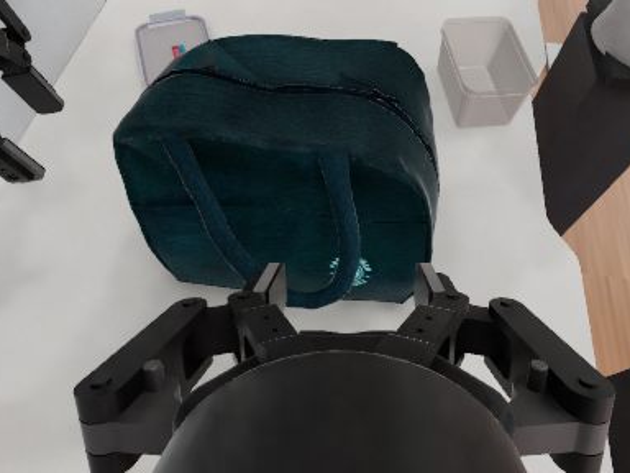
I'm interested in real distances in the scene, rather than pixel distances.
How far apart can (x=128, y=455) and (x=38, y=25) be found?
0.55 m

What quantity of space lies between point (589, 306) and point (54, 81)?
1.24 meters

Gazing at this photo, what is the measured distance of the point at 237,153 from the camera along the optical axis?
0.886 ft

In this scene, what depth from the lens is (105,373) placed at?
0.12 metres

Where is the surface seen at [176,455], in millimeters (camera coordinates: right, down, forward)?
(-21, 33, 68)

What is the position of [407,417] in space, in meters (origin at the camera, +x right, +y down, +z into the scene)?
(0.013, 0.026, 0.062)

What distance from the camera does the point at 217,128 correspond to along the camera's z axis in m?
0.26

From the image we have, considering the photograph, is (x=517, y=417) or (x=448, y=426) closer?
(x=448, y=426)

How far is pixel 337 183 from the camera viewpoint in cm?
25.2

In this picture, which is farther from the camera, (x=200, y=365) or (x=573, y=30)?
(x=573, y=30)

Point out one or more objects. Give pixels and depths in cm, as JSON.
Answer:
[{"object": "dark teal bag", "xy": [264, 192], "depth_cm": 29.4}, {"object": "clear lunch box", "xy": [473, 81], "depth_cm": 52.7}]

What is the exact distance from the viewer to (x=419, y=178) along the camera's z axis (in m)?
0.28

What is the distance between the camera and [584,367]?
4.37 inches

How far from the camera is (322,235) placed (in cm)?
31.4

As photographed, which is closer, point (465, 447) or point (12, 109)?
point (465, 447)

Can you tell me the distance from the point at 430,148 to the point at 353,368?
27.4cm

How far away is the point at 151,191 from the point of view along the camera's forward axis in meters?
0.32

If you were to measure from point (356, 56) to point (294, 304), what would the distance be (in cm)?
17.3
